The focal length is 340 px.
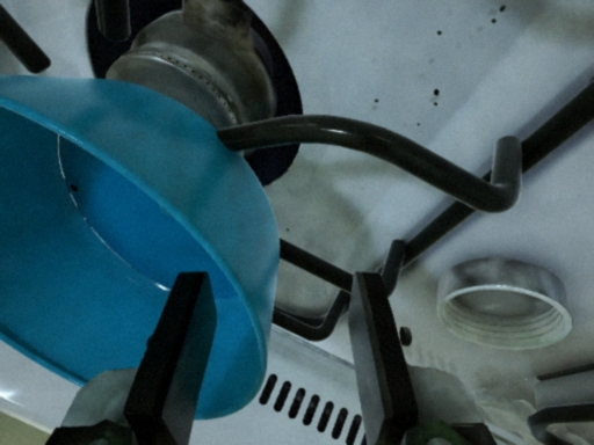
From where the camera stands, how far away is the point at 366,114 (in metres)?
0.13

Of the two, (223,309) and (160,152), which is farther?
(223,309)

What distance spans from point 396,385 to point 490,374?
0.543 feet

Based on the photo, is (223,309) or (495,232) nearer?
(495,232)

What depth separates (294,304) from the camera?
0.751 ft

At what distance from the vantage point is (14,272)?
131 millimetres

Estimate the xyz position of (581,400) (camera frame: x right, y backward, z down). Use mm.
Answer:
(128, -152, 80)

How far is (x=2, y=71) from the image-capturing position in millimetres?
172

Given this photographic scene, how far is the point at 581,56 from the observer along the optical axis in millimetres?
86

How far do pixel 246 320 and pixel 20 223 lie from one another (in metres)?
0.09

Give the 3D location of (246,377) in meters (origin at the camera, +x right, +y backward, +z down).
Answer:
(-0.016, -0.109, 0.050)

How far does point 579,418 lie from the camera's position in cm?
14.2

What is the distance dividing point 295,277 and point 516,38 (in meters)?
0.17

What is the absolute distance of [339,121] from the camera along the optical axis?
0.252 ft

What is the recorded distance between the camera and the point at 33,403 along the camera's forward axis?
0.668 ft

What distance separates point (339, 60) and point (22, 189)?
0.13 m

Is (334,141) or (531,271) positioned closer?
(334,141)

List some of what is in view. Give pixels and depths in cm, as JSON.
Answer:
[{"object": "metal jar lid", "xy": [520, 313], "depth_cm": 14.2}, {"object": "stove grate", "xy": [581, 414], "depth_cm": 14.1}]
